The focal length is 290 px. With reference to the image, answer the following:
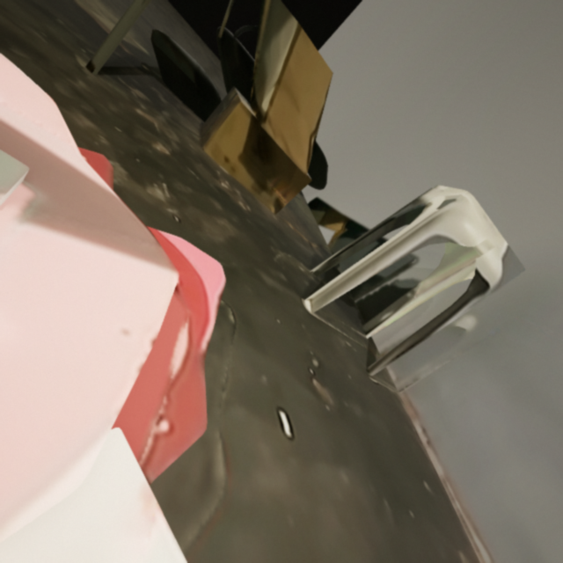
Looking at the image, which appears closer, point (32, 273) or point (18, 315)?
point (18, 315)

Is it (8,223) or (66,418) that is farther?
(8,223)

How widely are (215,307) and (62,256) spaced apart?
195 millimetres

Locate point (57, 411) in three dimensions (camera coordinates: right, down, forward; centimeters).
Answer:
(-12.4, 7.2, 16.1)

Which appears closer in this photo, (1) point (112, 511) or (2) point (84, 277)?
(1) point (112, 511)

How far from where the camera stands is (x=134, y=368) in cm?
21.0

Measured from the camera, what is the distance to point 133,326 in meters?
0.23

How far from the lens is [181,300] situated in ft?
1.14

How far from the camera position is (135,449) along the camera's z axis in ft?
0.70

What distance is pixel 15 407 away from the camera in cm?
14.9

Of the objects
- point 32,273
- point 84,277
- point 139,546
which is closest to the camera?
point 139,546

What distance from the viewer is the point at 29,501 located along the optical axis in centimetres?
13.3

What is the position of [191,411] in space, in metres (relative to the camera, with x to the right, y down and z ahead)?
(-0.083, 0.119, 0.266)

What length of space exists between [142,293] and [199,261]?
0.17m

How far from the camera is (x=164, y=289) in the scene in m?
0.28

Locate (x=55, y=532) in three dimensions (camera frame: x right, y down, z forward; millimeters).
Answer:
(-116, 129, 149)

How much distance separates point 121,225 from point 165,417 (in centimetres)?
19.0

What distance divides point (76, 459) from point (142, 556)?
7.2 cm

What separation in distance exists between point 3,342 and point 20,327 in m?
0.01

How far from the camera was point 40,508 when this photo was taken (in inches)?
5.27

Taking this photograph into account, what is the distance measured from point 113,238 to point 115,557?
0.766 ft

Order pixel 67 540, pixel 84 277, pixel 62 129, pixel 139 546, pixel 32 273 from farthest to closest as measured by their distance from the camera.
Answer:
pixel 62 129 → pixel 84 277 → pixel 32 273 → pixel 139 546 → pixel 67 540

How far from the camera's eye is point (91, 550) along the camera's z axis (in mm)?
155
